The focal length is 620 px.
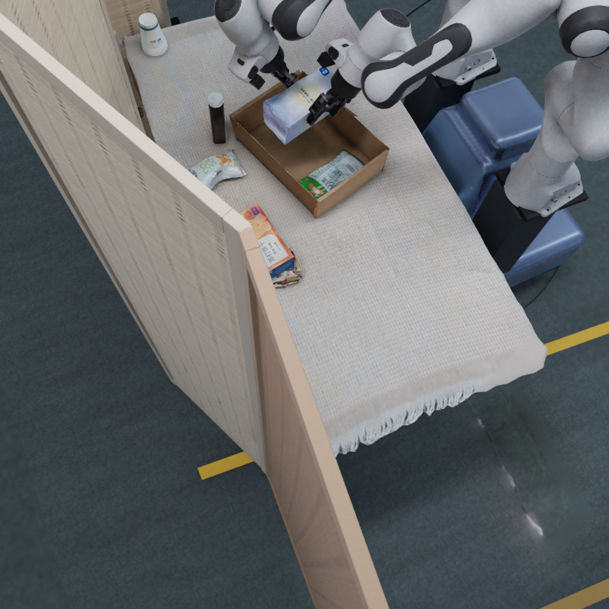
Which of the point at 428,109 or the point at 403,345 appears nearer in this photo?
the point at 403,345

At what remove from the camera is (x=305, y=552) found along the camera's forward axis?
1.493m

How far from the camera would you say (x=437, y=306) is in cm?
160.8

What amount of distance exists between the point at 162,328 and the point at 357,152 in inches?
30.10

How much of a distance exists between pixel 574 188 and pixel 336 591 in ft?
4.436

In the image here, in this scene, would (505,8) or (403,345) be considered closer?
(505,8)

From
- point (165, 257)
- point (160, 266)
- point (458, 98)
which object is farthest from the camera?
point (458, 98)

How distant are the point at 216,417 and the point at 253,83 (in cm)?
110.1

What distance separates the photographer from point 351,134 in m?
1.769

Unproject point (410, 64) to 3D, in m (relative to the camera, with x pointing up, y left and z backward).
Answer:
(0.489, -0.215, -1.260)

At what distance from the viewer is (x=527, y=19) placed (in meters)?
1.154

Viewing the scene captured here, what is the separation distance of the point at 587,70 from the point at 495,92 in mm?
602

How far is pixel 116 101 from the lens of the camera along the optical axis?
1.458 meters

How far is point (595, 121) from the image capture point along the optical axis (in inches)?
53.29

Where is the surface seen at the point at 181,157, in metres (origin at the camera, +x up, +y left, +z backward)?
(0.419, 0.350, -1.759)

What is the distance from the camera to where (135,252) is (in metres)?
1.043

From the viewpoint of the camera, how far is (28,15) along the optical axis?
0.949 metres
